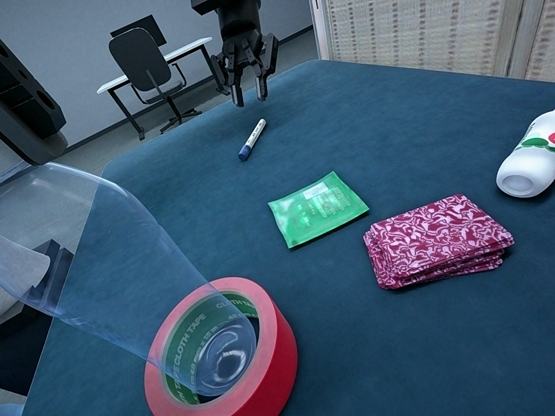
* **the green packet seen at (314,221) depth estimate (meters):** 0.291
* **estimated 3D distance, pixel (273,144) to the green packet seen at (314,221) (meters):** 0.240
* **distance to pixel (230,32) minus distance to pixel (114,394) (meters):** 0.249
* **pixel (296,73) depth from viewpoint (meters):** 0.776
